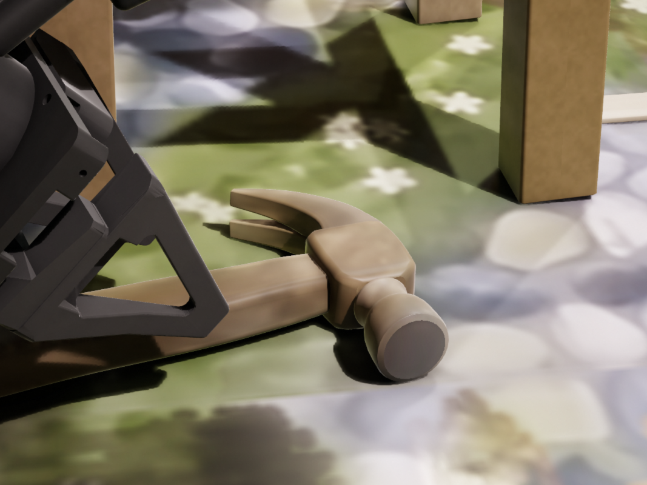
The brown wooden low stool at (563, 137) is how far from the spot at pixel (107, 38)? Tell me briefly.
Looks like 0.201 meters.
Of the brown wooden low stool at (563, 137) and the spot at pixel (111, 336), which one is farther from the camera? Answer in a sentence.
I think the brown wooden low stool at (563, 137).
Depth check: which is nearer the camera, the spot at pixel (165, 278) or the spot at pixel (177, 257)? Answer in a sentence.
The closer one is the spot at pixel (177, 257).
